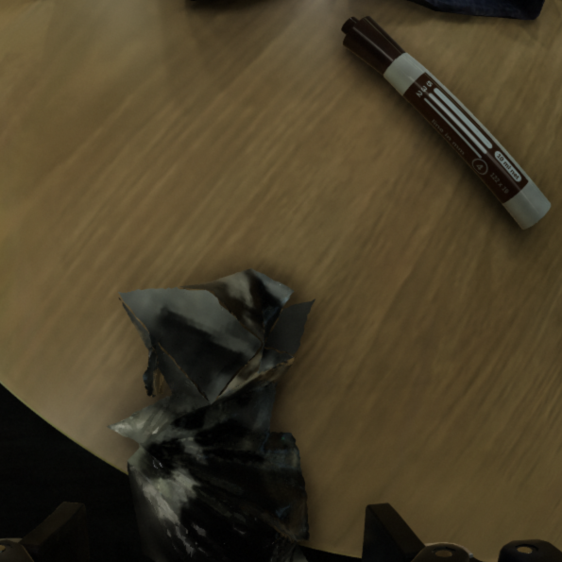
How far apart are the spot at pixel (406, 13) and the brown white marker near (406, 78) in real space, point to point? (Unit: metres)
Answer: 0.055 m.
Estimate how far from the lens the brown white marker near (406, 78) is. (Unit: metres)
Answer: 0.188 m.
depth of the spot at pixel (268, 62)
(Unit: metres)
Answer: 0.200 m.
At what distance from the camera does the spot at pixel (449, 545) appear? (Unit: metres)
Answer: 0.092 m.
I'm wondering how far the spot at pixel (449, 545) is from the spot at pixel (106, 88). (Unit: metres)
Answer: 0.212 m.
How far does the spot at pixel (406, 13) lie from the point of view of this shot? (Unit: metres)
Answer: 0.211 m.
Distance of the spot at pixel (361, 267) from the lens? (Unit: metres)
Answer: 0.192 m.
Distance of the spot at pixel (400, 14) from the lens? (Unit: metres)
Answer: 0.210 m.
